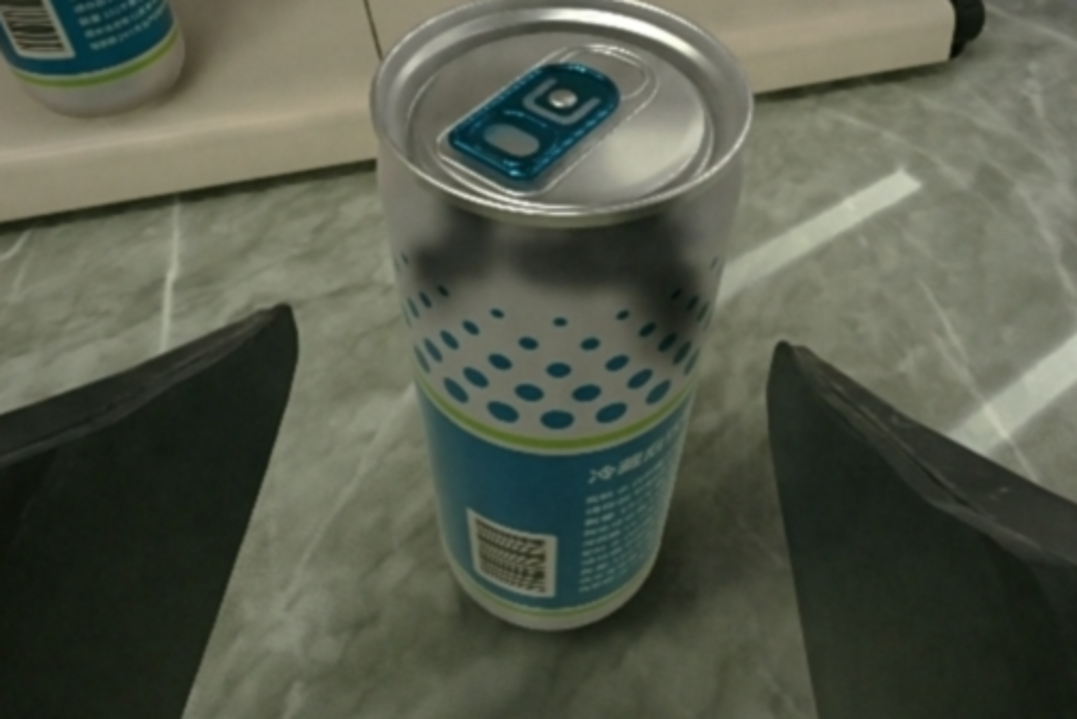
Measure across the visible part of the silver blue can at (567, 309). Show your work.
Real size ≈ 4.6 cm
Edges: (401, 309), (713, 309)
Apparent size = 713 - 401 = 312 px
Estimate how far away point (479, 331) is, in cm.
11.4
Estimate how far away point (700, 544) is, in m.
0.21
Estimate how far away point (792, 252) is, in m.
0.28
